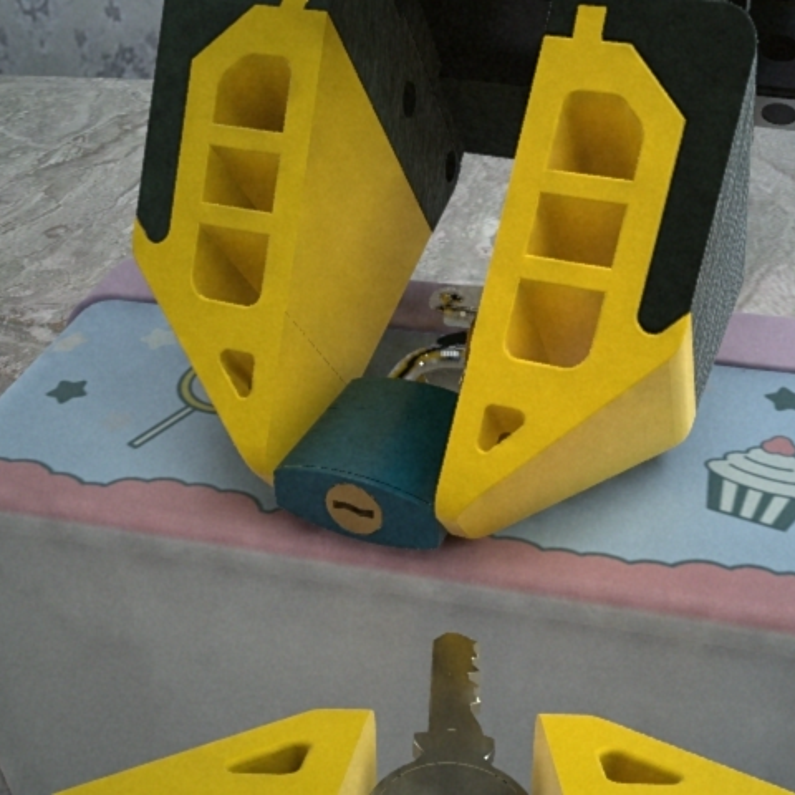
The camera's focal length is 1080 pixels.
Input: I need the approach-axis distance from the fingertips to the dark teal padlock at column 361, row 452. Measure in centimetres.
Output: 5.7
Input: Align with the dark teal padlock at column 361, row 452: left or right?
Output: left
